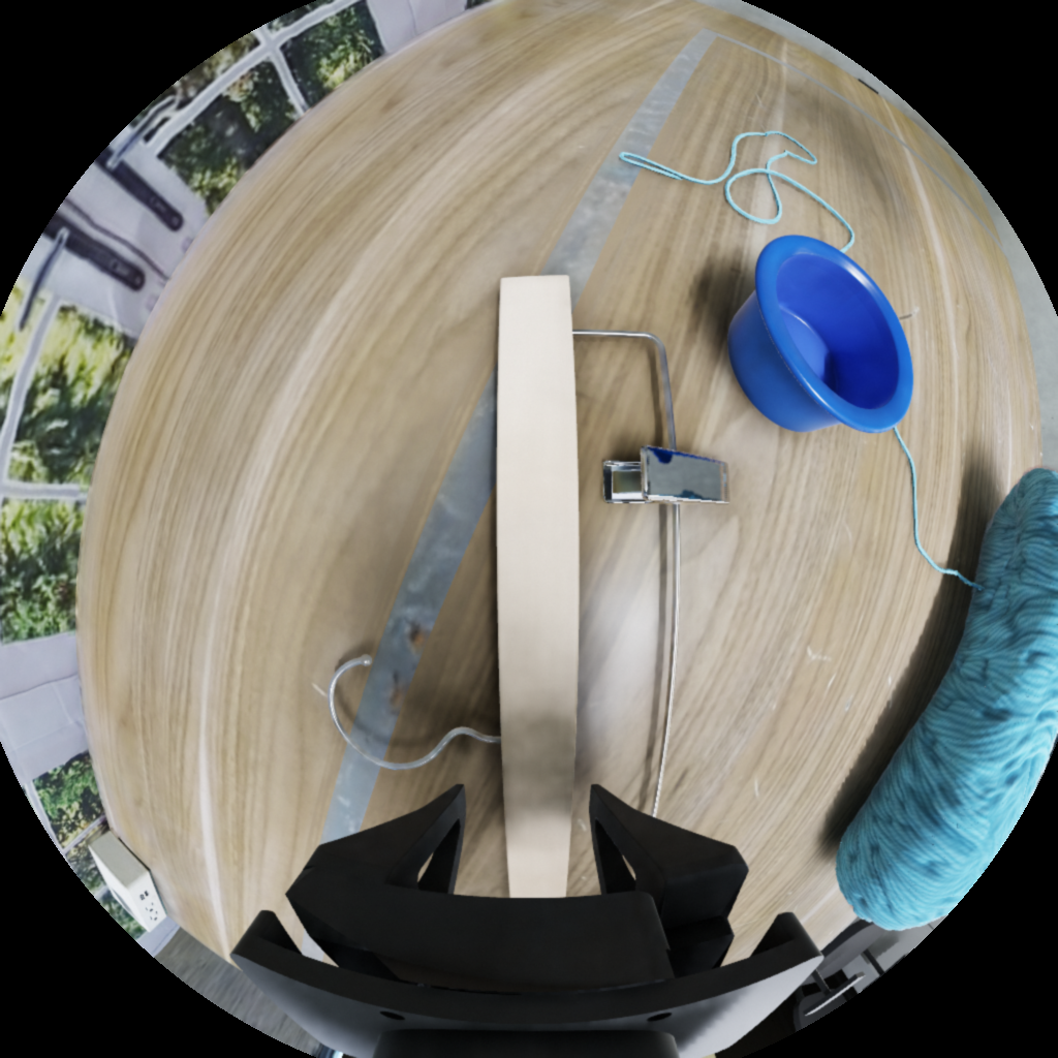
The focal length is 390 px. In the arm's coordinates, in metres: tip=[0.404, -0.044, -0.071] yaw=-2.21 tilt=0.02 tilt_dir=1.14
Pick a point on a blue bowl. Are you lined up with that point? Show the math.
Blue bowl: pixel (843, 365)
Spot straight below the gripper: (527, 791)
Error right in the image ≈ 0.147 m
Error up in the image ≈ 0.178 m
Image right, in the arm's axes = (cos(yaw), sin(yaw)) = (cos(-2.21), sin(-2.21)) = (-0.597, -0.803)
Image up, in the arm's axes = (-sin(yaw), cos(yaw)) = (0.803, -0.597)
Move = error right × image right + error up × image up = 0.147 × (-0.597, -0.803) + 0.178 × (0.803, -0.597) = (0.055, -0.224) m
Target = tip + move = (0.404, -0.044) + (0.055, -0.224) = (0.459, -0.268) m
Length of the move = √(0.055² + (-0.224)²) = 0.231 m
Lined up (within 0.02 m)? 0.231 ≥ 0.02, so no
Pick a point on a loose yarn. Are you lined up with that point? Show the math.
Loose yarn: pixel (778, 210)
Spot straight below the gripper: (527, 791)
Error right in the image ≈ 0.142 m
Error up in the image ≈ 0.282 m
Image right, in the arm's axes = (cos(yaw), sin(yaw)) = (cos(-2.21), sin(-2.21)) = (-0.597, -0.803)
Image up, in the arm's axes = (-sin(yaw), cos(yaw)) = (0.803, -0.597)
Move = error right × image right + error up × image up = 0.142 × (-0.597, -0.803) + 0.282 × (0.803, -0.597) = (0.142, -0.282) m
Target = tip + move = (0.404, -0.044) + (0.142, -0.282) = (0.546, -0.326) m
Length of the move = √(0.142² + (-0.282)²) = 0.316 m
Lined up (within 0.02 m)? 0.316 ≥ 0.02, so no
